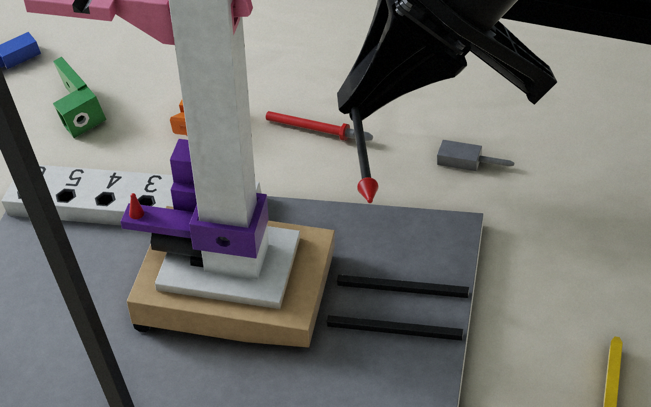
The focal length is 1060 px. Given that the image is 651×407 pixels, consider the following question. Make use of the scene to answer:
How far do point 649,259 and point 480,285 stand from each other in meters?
0.098

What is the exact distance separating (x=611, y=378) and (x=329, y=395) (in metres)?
0.144

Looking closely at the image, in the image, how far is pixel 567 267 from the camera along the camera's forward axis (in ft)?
1.991

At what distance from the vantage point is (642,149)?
26.29 inches

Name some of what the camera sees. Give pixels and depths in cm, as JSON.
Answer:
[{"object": "grey block", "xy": [451, 149], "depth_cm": 67.0}, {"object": "collar", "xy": [166, 224], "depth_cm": 56.4}, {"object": "green bracket", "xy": [83, 116], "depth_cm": 73.5}, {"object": "lath", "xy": [614, 353], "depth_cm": 54.7}, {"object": "red rod", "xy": [295, 121], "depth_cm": 70.7}, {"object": "blue block", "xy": [21, 47], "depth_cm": 78.5}]

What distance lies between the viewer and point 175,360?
1.881 feet

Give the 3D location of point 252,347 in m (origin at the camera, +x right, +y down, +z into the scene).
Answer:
(-0.040, 0.078, 0.575)

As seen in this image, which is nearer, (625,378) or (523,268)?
(625,378)

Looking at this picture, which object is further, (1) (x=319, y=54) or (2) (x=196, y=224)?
(1) (x=319, y=54)

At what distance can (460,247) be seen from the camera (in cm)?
61.1

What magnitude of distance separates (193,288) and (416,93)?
242 mm

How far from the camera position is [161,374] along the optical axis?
56.8cm

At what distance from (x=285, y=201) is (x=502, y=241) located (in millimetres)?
134

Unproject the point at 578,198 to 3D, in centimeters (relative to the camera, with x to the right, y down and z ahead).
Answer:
(15.4, -0.3, 64.4)

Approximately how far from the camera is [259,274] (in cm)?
57.1

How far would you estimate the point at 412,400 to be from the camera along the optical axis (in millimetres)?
542

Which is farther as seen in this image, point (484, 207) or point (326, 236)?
point (484, 207)

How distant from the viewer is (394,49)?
0.583m
